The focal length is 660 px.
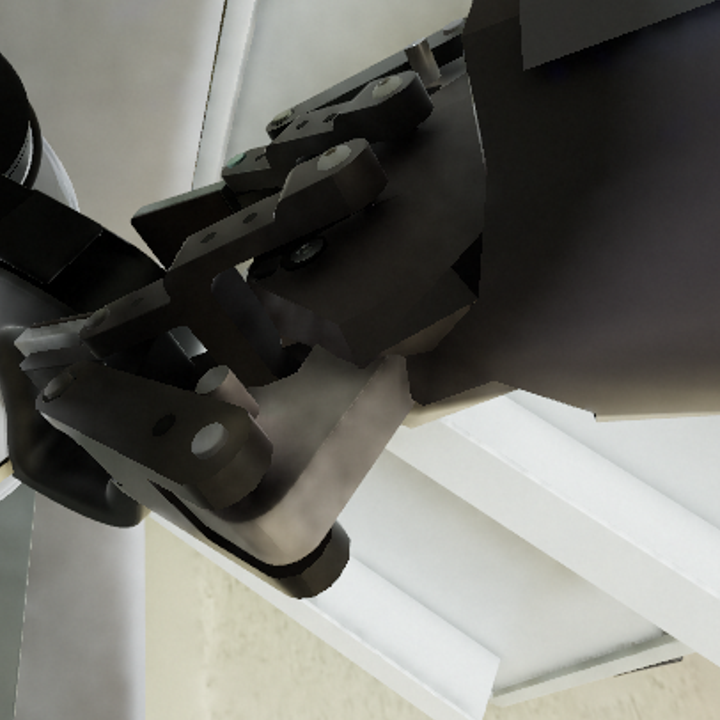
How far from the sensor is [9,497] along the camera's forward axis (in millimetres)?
479

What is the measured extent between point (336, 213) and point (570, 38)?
4.3cm

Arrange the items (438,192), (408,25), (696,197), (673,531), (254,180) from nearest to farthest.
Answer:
(696,197), (438,192), (254,180), (408,25), (673,531)

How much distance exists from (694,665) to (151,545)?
0.67 meters

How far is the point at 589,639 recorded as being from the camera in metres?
0.59

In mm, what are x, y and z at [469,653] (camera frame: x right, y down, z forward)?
(101, 280, 682)

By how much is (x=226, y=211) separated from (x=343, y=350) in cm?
9.2

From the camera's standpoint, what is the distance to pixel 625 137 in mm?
68

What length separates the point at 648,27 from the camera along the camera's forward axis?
0.07 metres

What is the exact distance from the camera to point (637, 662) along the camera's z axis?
566 millimetres

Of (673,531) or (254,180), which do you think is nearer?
(254,180)

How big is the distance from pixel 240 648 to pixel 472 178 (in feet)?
2.30

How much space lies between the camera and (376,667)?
624 millimetres

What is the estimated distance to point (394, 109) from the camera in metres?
0.11

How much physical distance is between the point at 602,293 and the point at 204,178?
0.38 m

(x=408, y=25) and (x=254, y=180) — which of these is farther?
(x=408, y=25)

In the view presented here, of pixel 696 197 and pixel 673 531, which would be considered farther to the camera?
pixel 673 531

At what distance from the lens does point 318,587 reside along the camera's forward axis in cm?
8.6

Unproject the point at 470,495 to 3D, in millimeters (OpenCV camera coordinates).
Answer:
(60, 75, 390)

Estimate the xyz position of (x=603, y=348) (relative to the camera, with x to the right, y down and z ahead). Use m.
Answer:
(0.028, -0.002, 0.081)

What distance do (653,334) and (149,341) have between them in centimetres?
8.8

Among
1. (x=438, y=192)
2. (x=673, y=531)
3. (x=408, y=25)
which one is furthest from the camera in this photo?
(x=673, y=531)

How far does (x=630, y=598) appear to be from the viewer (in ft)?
1.27
